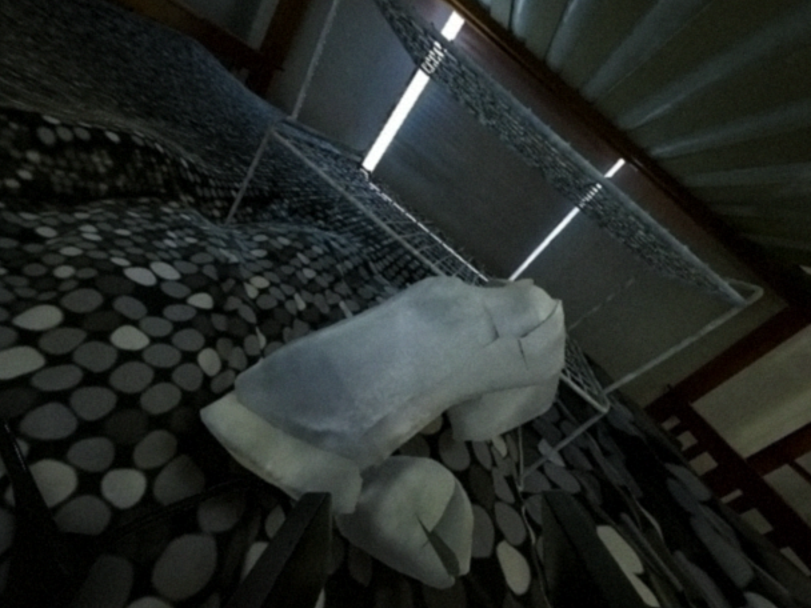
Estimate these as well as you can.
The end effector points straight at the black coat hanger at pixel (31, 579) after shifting seven inches to the left and two inches down.
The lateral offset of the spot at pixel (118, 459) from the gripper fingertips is eight inches to the left.
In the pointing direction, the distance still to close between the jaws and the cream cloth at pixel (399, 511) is three inches.
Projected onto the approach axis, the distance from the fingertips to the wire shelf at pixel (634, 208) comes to nine inches.
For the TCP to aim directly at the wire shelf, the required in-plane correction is eight inches to the right and six inches up.
